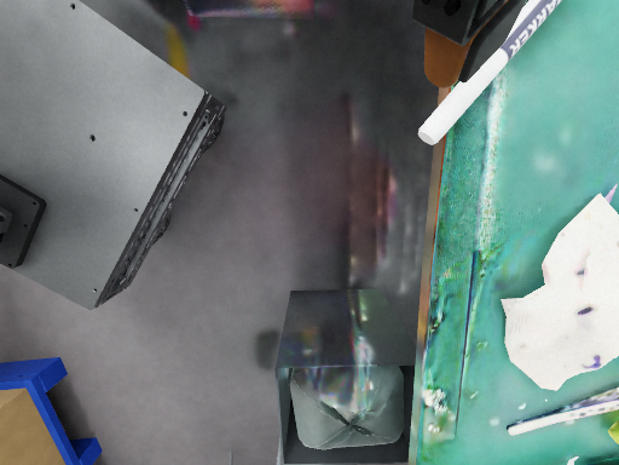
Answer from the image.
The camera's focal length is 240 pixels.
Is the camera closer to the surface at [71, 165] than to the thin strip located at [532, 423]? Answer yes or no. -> no
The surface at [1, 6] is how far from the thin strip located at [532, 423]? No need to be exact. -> 97 cm
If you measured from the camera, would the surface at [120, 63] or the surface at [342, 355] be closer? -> the surface at [120, 63]
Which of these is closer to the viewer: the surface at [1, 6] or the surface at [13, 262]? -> the surface at [1, 6]
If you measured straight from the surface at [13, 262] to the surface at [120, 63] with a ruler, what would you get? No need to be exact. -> 51 cm
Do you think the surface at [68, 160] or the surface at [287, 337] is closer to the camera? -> the surface at [68, 160]
